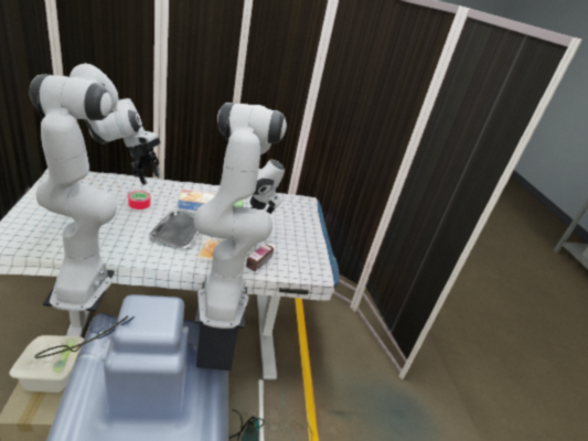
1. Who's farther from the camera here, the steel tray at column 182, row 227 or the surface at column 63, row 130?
The steel tray at column 182, row 227 is deeper.
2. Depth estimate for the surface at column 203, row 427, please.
Approximately 5.0 feet.
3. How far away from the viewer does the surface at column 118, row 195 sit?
The surface at column 118, row 195 sits about 6.5 feet away.
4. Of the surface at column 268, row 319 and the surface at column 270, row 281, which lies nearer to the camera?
I'd say the surface at column 270, row 281.
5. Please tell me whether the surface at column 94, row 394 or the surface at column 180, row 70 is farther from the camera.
The surface at column 180, row 70 is further away.
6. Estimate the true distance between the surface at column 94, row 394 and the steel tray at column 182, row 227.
roughly 2.4 feet
